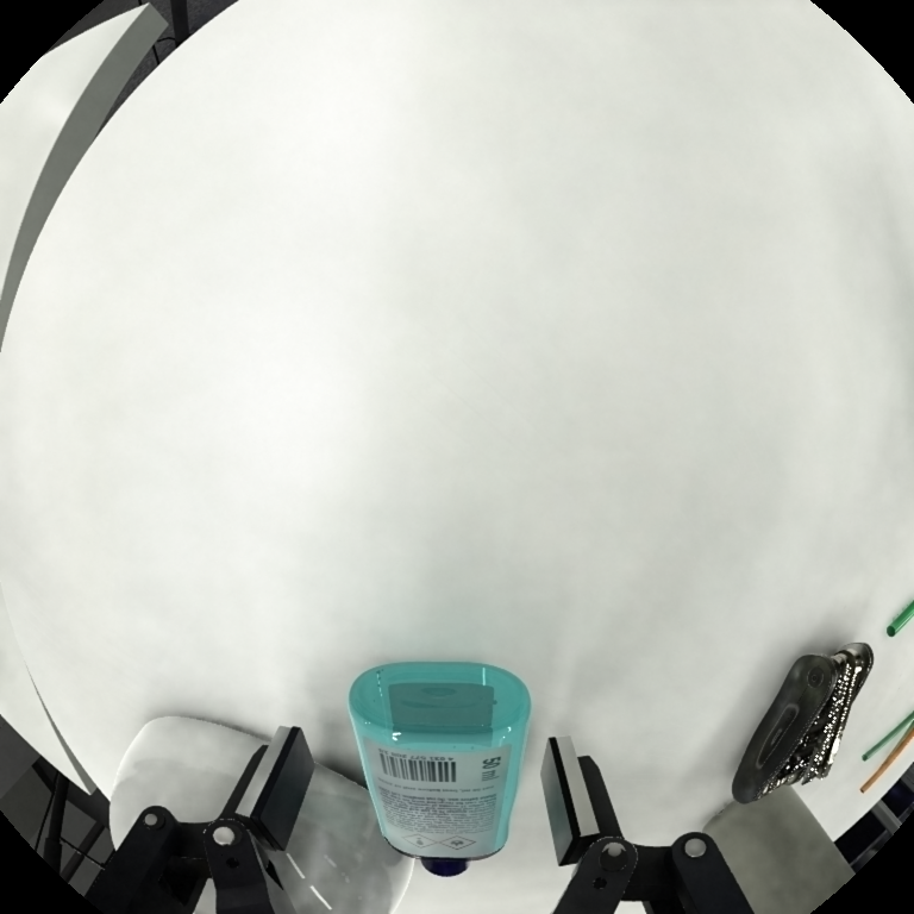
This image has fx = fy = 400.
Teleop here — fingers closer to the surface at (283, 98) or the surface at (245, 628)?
the surface at (245, 628)
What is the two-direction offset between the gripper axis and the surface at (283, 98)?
left by 4.4 cm, up by 20.2 cm
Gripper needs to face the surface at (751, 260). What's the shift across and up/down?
right by 10.0 cm, up by 15.1 cm
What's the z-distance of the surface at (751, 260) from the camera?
approximately 8.8 cm
